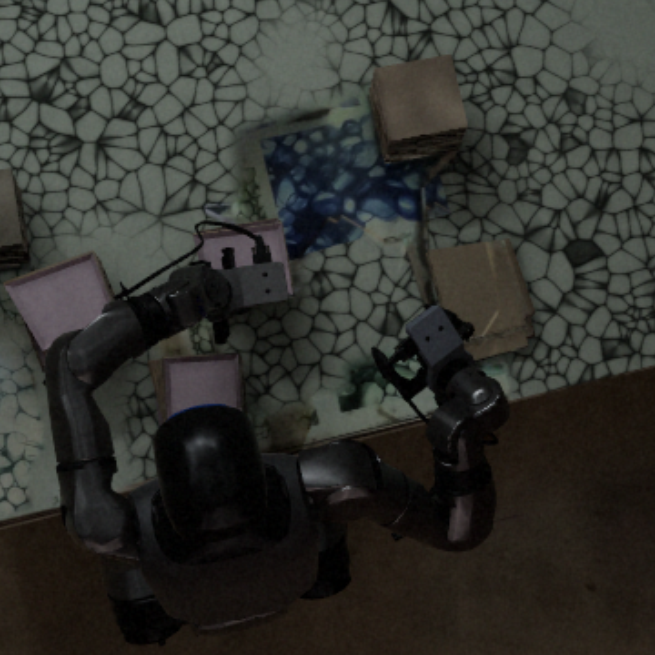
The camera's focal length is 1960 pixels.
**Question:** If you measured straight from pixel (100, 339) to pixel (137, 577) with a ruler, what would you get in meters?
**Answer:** 0.48 metres.

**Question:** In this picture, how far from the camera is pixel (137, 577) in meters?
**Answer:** 2.56 metres.

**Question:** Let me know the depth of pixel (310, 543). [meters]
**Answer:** 2.21 metres.

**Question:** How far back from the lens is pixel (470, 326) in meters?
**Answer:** 2.35 metres.

